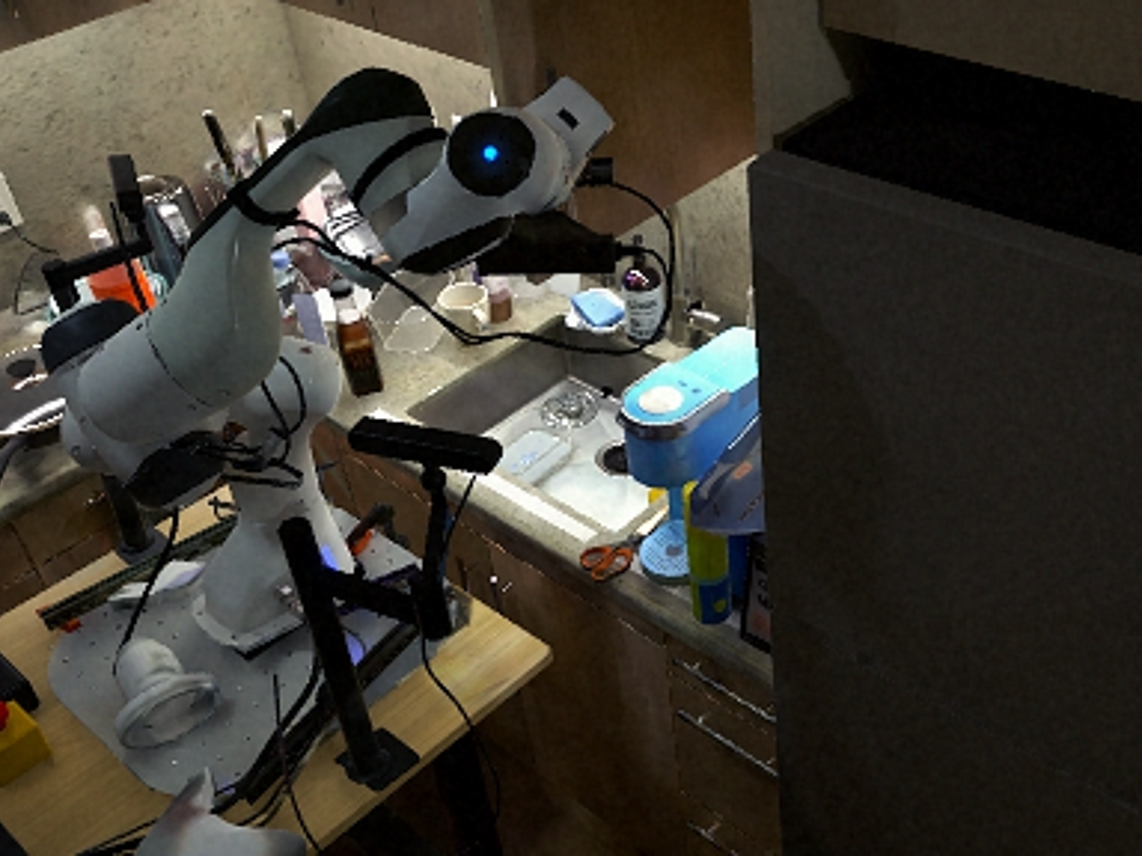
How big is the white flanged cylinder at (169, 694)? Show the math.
True span ≈ 12.1 cm
Edge pixels: (121, 694), (222, 694)
Span in the image = 222 - 121 = 101 px
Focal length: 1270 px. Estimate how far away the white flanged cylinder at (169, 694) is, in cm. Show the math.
Depth = focal length × true span / span in the image = 1270 × 12.1 / 101 = 152.1 cm
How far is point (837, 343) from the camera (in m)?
1.112
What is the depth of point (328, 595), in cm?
135.4
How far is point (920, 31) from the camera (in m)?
1.049
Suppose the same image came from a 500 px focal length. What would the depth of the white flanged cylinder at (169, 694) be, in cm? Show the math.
Depth = focal length × true span / span in the image = 500 × 12.1 / 101 = 59.9 cm
